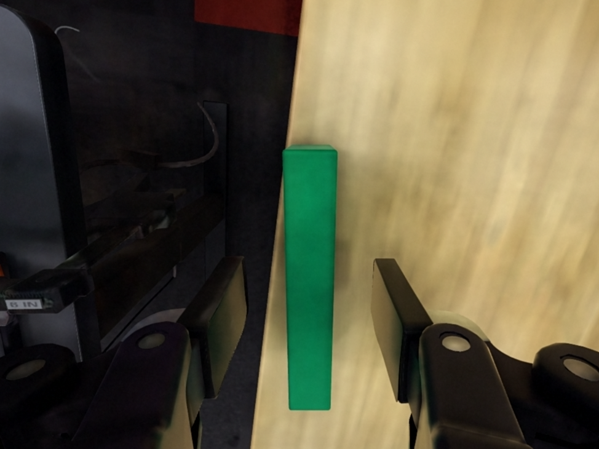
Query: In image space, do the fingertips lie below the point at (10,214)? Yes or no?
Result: yes
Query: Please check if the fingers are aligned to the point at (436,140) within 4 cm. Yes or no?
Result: no
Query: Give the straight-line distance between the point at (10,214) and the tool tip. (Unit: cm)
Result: around 23.8 cm
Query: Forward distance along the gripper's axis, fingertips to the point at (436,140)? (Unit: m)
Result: around 0.015 m
